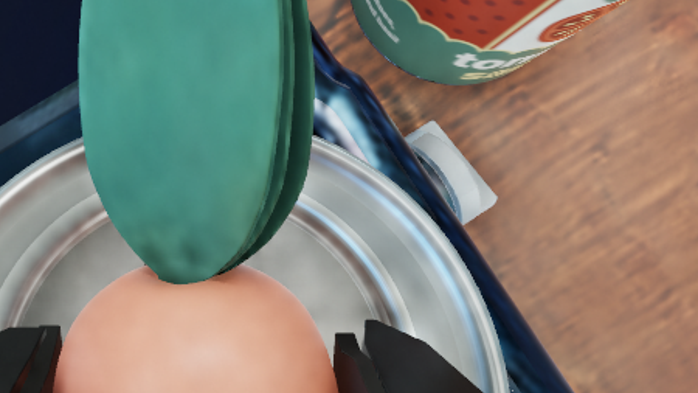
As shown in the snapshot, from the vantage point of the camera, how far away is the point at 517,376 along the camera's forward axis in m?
0.149

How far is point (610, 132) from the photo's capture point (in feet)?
0.696

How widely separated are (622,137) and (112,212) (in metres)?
0.177

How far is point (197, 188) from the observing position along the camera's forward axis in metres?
0.068

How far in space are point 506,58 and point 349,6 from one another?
4.9 centimetres

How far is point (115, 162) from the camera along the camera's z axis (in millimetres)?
71

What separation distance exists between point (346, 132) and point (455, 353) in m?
0.056

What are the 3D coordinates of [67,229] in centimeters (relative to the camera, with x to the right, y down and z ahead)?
(-5.8, 0.7, 11.7)

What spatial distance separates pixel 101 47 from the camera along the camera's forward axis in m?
0.068

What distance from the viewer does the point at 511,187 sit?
202mm

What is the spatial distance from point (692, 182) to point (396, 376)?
0.171 meters

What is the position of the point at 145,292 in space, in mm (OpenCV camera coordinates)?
(-24, 11, 69)

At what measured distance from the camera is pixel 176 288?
0.229 ft

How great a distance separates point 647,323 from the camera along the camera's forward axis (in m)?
0.208
